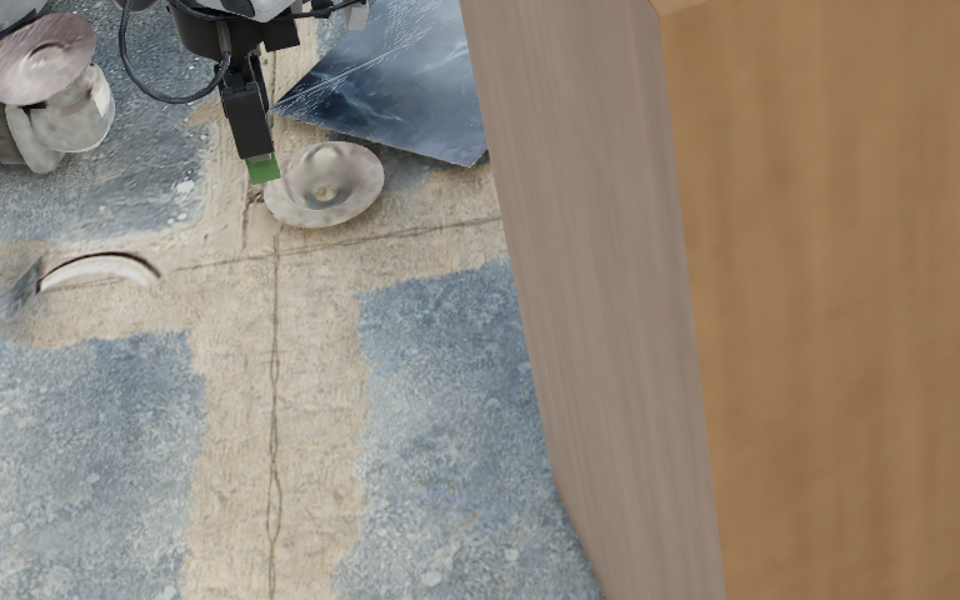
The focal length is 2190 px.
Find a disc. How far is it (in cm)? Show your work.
Pixel: (346, 168)
Edge pixels: (263, 196), (383, 172)
Span in the image = sqrt((383 - 263)^2 + (196 - 172)^2) = 122 px
Real span ≈ 9.9 cm
Depth = focal length * real span / span in the image = 2190 * 9.9 / 122 = 177.7 cm
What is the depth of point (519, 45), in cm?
108.7
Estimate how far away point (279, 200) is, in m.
1.78
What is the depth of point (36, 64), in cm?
179.0
